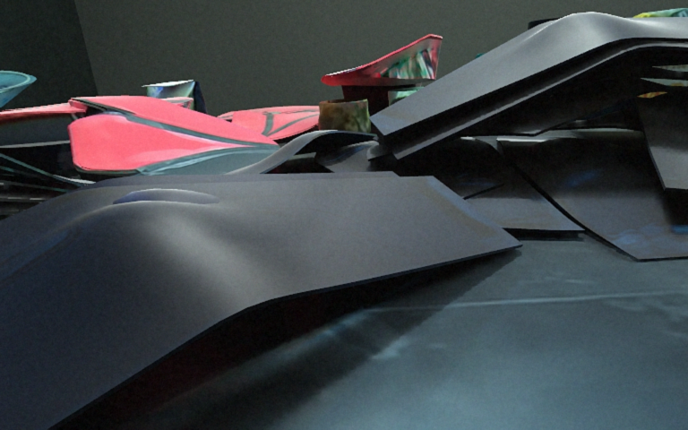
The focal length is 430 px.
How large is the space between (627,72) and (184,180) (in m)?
0.293

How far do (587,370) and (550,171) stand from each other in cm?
18.2

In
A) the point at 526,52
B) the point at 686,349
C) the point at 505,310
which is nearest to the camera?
the point at 686,349

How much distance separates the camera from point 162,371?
0.147 metres

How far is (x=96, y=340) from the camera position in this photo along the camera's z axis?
107mm

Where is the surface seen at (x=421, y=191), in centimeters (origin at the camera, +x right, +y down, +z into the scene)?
(4.3, -1.3, 23.7)

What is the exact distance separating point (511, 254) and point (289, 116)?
1.847 feet

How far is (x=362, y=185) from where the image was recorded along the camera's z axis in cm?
22.2

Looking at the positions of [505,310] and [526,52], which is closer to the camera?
[505,310]

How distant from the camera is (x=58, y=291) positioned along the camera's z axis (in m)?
0.116

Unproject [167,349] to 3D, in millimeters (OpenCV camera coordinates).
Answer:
(-43, 33, 106)

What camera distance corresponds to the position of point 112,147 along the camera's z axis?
414mm

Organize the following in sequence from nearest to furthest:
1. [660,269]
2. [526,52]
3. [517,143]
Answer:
[660,269] → [526,52] → [517,143]

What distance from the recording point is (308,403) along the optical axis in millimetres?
128

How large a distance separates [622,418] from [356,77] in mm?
477

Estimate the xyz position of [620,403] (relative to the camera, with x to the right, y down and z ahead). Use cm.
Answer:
(7.6, 5.2, 11.9)

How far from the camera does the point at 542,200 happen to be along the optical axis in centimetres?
25.7

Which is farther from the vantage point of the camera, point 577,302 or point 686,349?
point 577,302

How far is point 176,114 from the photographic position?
1.615ft

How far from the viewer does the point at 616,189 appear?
0.840 ft

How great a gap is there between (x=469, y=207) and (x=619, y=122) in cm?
14.3

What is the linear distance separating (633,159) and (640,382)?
20.9cm

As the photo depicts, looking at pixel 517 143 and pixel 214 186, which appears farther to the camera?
pixel 517 143
